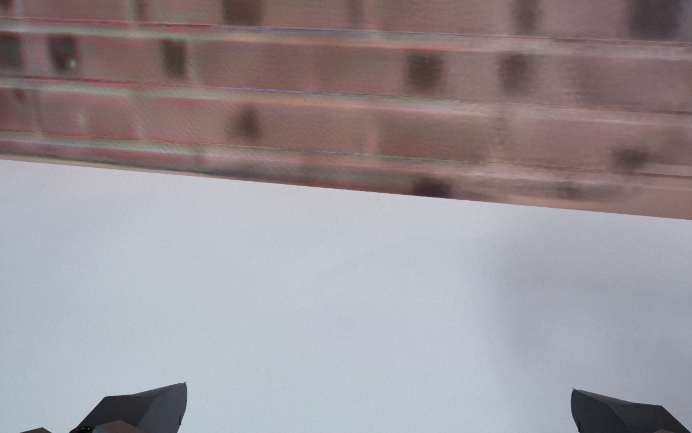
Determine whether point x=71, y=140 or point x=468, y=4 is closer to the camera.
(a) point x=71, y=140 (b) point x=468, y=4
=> b
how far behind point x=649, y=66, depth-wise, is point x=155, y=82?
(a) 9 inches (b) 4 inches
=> b
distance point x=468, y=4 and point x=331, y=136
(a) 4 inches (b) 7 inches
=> b
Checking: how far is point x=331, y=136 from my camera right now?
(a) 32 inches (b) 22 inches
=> a
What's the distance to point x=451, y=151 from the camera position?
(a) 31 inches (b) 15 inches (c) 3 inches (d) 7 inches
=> a
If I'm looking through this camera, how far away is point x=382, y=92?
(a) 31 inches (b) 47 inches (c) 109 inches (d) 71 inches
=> a
